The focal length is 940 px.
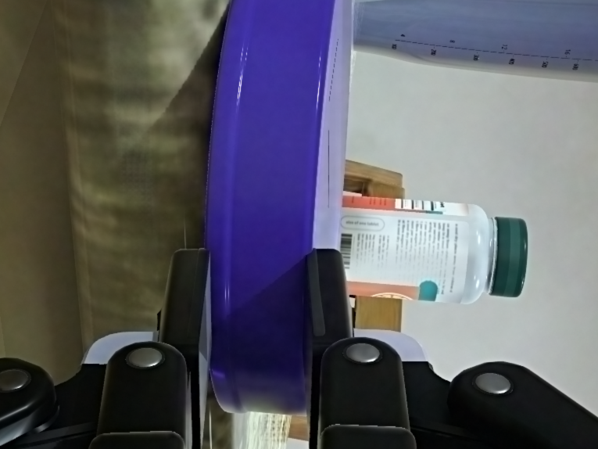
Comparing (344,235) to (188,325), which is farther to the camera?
(344,235)

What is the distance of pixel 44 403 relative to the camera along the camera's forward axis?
5.19 inches

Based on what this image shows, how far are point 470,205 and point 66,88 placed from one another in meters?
0.311

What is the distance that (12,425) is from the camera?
128 millimetres

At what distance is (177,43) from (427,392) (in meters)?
0.084

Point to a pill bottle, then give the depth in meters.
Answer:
[407,229], 0.459 meters

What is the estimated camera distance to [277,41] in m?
0.181

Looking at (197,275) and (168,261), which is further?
(168,261)

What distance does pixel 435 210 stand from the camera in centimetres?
46.6

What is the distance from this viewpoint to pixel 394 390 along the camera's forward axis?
13.3 centimetres

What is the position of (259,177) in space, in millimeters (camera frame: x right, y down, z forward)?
(-7, -9, 175)

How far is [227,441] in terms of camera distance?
236 millimetres

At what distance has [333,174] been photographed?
8.97 inches

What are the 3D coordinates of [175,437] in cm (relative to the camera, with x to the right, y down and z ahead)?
(-1.6, 2.7, 11.8)

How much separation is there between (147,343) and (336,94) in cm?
9.3

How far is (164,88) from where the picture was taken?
0.607 ft

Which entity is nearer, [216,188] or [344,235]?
[216,188]
